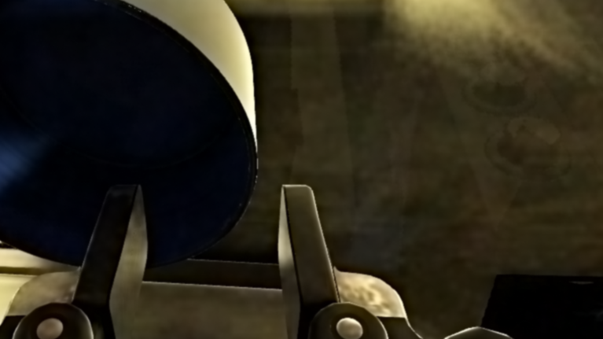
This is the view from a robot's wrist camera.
Quick check: fingertips to the mug, along the approach axis, how far (meters)?
0.083 meters
need to line the fingers up with the mug, which way, left or right?
left
Would the gripper have to move left or right to meet pixel <541, 210>?
right
Tell me how much farther the gripper must advance to line up with pixel <541, 210>. (in meters)
0.072 meters
